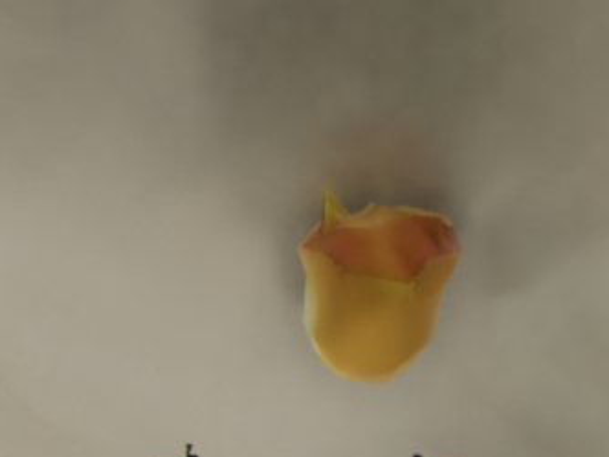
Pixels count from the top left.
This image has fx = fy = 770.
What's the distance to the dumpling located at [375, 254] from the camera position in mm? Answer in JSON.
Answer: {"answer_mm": 145}
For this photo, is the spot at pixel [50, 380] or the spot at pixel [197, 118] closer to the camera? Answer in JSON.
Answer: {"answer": "spot at pixel [197, 118]"}
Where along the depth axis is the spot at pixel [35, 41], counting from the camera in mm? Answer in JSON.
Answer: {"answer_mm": 141}
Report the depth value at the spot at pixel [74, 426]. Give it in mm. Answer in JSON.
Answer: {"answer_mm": 205}
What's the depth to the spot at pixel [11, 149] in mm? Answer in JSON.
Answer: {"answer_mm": 155}
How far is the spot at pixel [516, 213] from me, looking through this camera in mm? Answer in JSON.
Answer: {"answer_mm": 163}
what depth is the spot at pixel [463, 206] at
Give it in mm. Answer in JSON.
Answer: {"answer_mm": 162}
